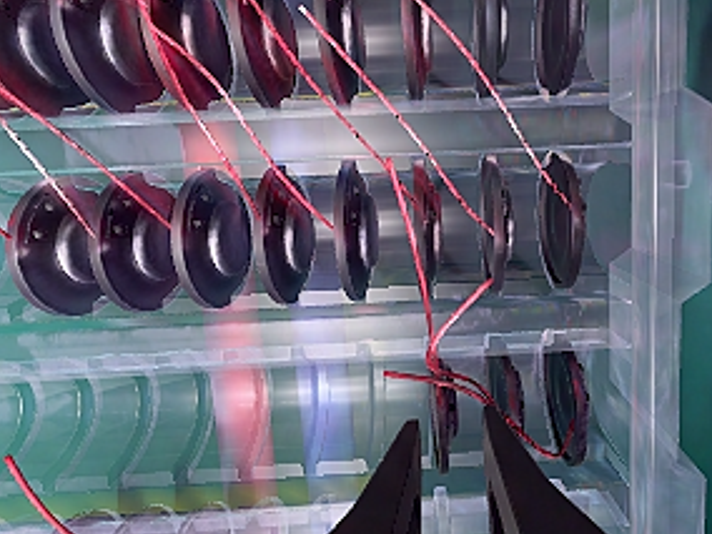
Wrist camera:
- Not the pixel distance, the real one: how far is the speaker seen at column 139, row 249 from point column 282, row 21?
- About 7.2 centimeters apart.
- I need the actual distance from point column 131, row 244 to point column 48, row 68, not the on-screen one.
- Close to 5.0 centimeters.
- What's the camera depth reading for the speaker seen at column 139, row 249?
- 13.6 centimeters, roughly.
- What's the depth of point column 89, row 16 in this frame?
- Somewhere near 12.1 centimeters.
